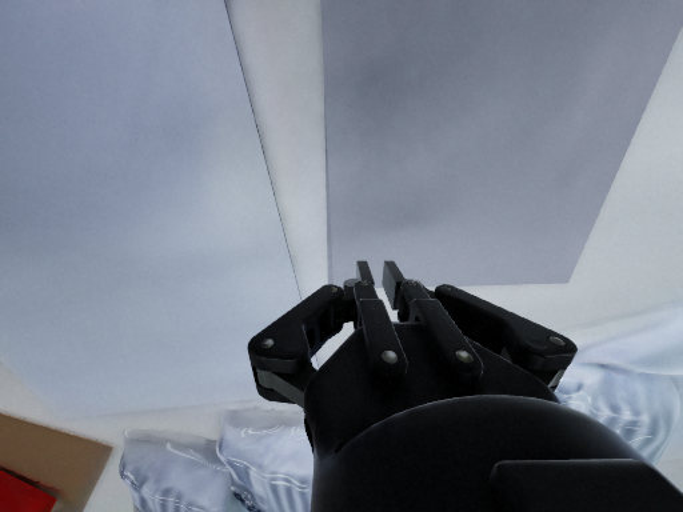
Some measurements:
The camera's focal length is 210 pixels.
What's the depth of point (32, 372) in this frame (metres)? Approx. 0.332 metres.
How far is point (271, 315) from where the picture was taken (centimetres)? Approx. 30.2 centimetres.
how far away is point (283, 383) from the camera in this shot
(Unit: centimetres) Approx. 7.8 centimetres.
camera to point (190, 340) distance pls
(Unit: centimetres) Approx. 31.6 centimetres.
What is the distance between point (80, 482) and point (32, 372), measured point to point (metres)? Approx. 0.335 metres.
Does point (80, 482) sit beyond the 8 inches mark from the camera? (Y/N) Y.
